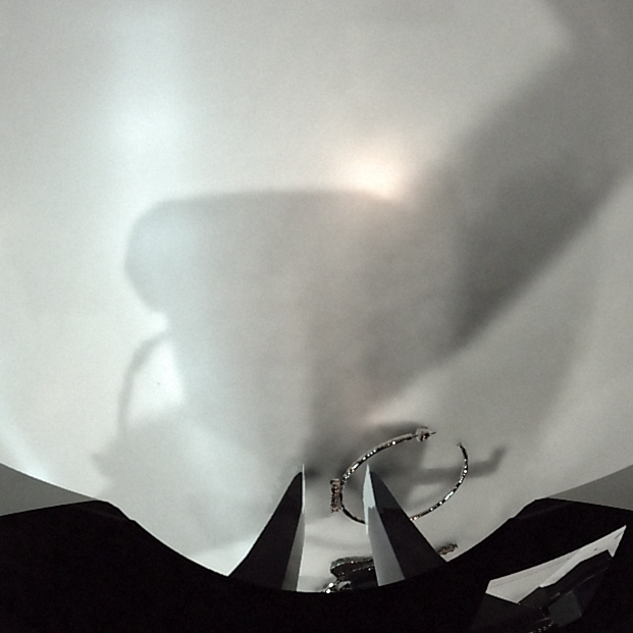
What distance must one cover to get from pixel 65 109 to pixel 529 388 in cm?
17.7

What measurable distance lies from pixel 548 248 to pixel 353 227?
61 millimetres

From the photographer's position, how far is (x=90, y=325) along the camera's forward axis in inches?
3.49

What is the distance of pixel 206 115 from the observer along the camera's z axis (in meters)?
0.066

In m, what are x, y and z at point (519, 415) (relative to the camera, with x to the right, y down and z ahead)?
(0.078, 0.038, 0.105)

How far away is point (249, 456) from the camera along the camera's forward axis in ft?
0.361

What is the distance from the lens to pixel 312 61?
0.201 ft

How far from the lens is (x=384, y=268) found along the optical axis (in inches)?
3.25

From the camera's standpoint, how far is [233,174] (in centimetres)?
7.3

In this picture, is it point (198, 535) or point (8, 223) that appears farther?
point (198, 535)

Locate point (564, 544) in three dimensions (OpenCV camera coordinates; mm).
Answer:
(14, 13, 11)

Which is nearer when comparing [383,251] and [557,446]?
[383,251]

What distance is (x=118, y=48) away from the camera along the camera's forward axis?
0.056 m

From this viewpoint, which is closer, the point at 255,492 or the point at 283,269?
the point at 283,269

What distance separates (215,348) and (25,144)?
0.093 metres

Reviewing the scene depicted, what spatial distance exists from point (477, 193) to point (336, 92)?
0.143 ft

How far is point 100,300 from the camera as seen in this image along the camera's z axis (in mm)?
85
